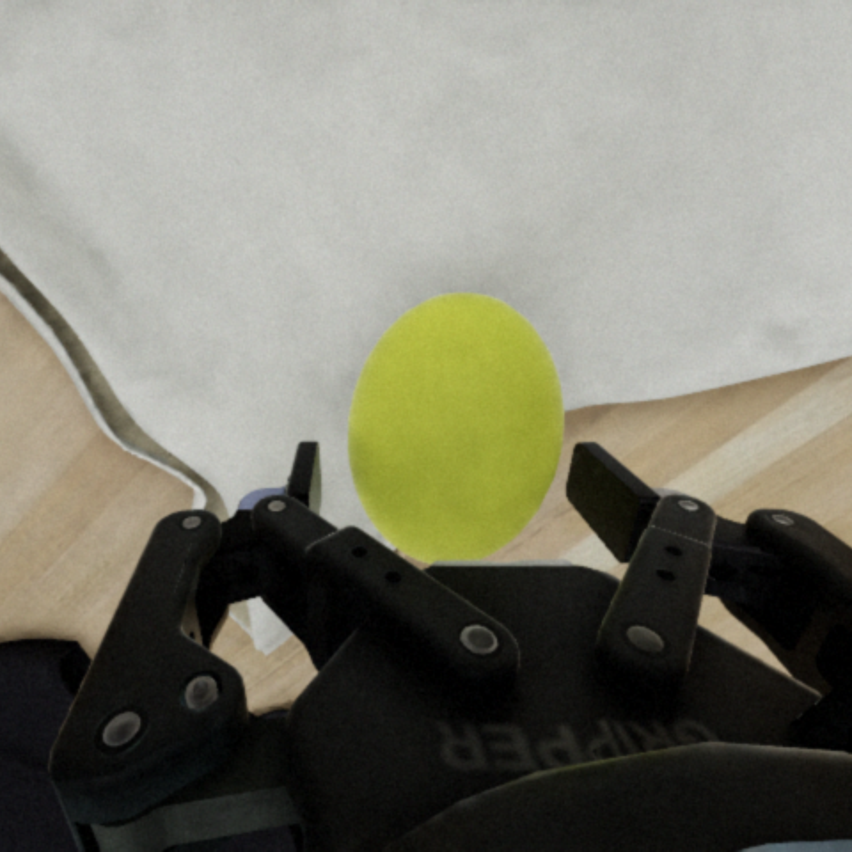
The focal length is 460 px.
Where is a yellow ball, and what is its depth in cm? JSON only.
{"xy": [485, 370], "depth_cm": 11.9}
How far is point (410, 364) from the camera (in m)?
0.125
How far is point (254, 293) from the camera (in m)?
0.180
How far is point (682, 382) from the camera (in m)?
0.181
